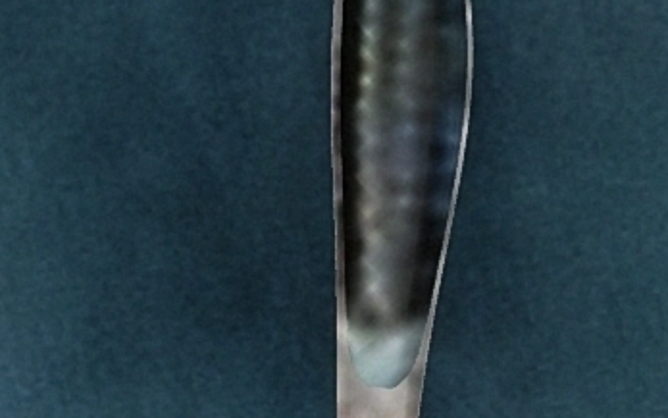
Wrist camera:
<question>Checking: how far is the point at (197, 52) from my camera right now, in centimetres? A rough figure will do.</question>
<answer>23 cm or so.</answer>
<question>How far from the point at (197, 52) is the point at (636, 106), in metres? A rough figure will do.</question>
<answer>Around 0.08 m, point to point.</answer>
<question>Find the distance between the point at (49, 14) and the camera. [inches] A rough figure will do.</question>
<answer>Maybe 9 in.</answer>
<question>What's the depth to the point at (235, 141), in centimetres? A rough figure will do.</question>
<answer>About 24 cm.</answer>
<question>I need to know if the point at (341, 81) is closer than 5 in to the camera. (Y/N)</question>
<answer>N</answer>
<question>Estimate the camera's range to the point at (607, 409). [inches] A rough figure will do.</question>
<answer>Maybe 10 in.</answer>
